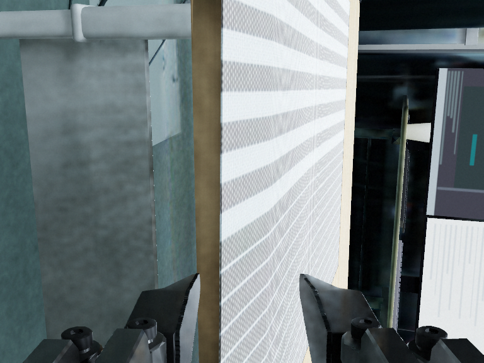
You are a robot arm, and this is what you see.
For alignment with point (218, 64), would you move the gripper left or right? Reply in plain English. Relative to the end effector, point (218, 64) falls on the left.
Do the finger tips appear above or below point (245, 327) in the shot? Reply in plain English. In the shot, the finger tips are above point (245, 327).
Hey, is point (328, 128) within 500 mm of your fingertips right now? yes
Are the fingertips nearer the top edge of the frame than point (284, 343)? Yes.
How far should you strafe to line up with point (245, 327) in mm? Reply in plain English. The lateral move that lines the hand up with point (245, 327) is 1 mm to the left.
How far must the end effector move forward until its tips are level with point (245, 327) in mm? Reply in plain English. Along where the gripper points, the separation between its tips and point (245, 327) is 55 mm.
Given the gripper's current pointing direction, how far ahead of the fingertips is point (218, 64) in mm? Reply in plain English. The remaining forward travel before the fingers are even with point (218, 64) is 48 mm.
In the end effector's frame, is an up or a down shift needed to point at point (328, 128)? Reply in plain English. To aim directly at point (328, 128), the end effector must shift, in its own frame, up.
